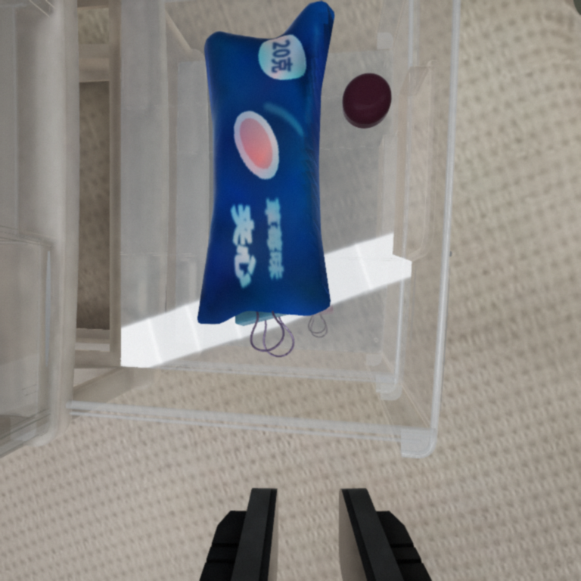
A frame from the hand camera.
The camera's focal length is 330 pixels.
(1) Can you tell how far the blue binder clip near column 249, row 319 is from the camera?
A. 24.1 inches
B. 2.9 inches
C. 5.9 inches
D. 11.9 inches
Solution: C
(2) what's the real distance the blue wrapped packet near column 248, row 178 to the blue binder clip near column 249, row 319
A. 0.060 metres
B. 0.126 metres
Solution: A
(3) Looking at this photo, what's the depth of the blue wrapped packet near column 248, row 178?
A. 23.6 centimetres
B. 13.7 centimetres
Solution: B
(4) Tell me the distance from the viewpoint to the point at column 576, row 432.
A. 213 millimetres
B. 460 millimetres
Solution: A
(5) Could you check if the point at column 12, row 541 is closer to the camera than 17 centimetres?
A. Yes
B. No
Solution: B
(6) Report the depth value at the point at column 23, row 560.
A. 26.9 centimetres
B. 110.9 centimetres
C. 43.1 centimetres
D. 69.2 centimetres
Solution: A
